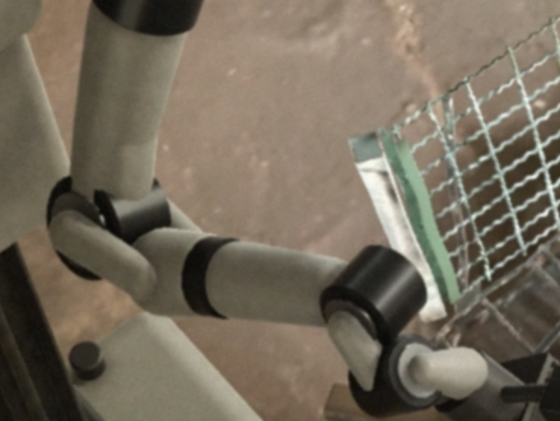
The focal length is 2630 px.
Depth of the surface at [176, 356] minus depth of the wire cage at [386, 196]?
Options: 0.74 m | 1.10 m
Answer: 1.10 m
Assess if the surface at [173, 406] is at a larger distance from the camera than the surface at [3, 84].
Options: Yes | No
Answer: Yes
If you measured straight from the surface at [173, 406] to the wire cage at [386, 196] with a ruler, what would you get?
Options: 1.11 m | 2.27 m
Answer: 1.11 m
Checking: how far is the surface at [424, 221] from my camera right now?
Options: 1.24 m | 2.05 m
Answer: 2.05 m
Tell me the distance from the camera to the surface at [168, 273].
Options: 3.57 m | 1.19 m | 6.20 m | 2.06 m
Answer: 2.06 m
